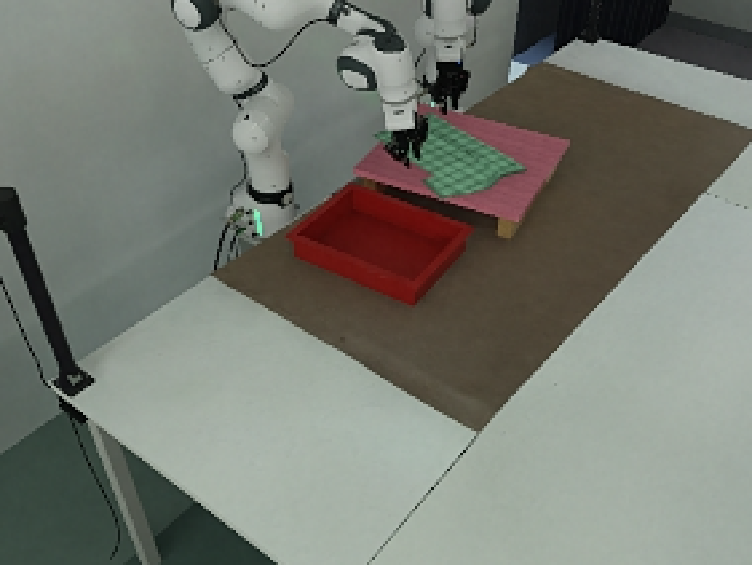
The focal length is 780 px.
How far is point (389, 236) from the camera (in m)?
2.056
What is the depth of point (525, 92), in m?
2.684
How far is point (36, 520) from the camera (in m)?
2.273
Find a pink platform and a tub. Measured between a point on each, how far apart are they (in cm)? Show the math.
Pink platform: at (378, 164), depth ≈ 214.6 cm
Tub: at (341, 231), depth ≈ 206.9 cm
Gap across the image ≈ 21.8 cm
Depth gap = 214.6 − 206.9 = 7.7 cm
Straight-line distance = √(gap across the image² + depth gap²) = √(21.8² + 7.7²) = 23.1 cm
